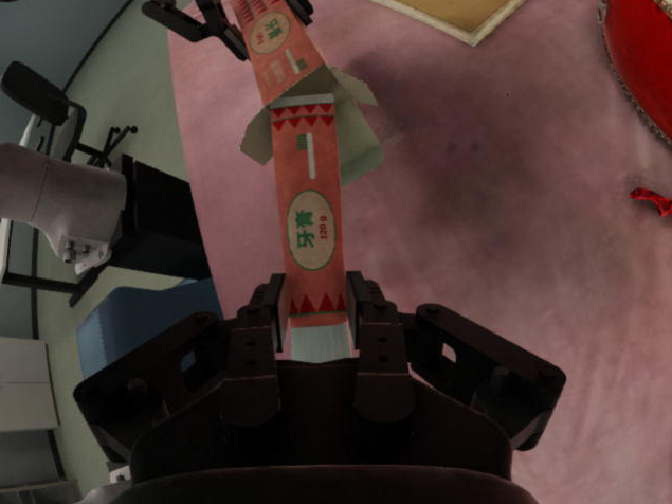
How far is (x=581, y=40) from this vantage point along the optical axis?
7.99 inches

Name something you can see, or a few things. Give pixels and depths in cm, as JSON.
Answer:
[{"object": "brown spiral notebook", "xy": [467, 7], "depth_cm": 24.5}, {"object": "yellow rubber chicken", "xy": [665, 207], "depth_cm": 15.1}]

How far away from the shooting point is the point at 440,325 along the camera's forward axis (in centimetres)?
10.1

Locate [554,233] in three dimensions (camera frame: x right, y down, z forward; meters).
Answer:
(0.161, -0.012, 0.206)

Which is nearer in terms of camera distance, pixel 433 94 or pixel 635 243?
pixel 635 243

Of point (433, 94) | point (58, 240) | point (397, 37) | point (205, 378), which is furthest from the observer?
point (58, 240)

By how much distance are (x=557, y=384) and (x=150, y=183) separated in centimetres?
59.5

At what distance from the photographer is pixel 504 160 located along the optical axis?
230 millimetres

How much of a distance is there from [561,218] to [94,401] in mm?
277

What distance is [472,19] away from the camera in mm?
242

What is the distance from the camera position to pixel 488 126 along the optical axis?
0.239 m

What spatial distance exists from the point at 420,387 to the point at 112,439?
7.9 centimetres

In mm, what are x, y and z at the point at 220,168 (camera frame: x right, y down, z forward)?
(-138, -100, 367)

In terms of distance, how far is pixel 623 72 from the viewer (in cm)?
15.9

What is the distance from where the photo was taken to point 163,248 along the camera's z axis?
0.520m

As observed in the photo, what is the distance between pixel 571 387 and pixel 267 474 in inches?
9.72

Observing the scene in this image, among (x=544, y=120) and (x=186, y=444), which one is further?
(x=544, y=120)

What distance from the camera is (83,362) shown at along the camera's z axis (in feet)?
1.375
